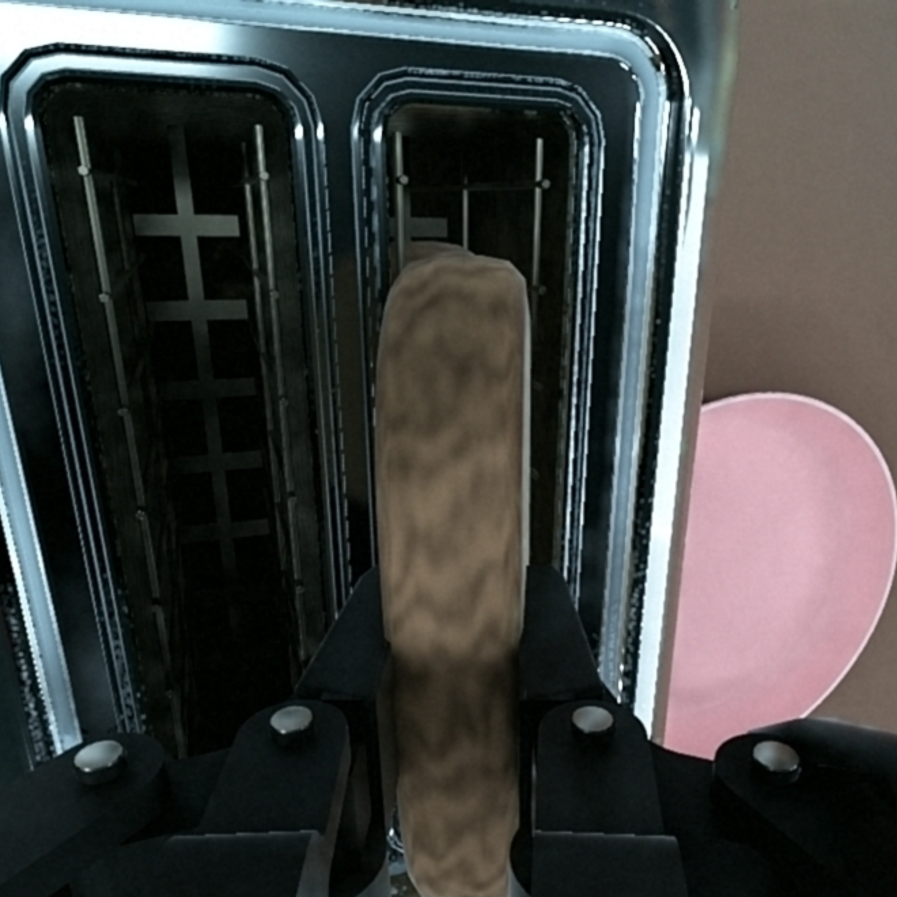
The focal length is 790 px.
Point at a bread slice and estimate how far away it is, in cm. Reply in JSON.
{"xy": [458, 494], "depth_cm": 9.7}
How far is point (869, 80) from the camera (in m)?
0.339
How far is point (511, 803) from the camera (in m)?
0.117
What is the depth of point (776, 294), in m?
0.361
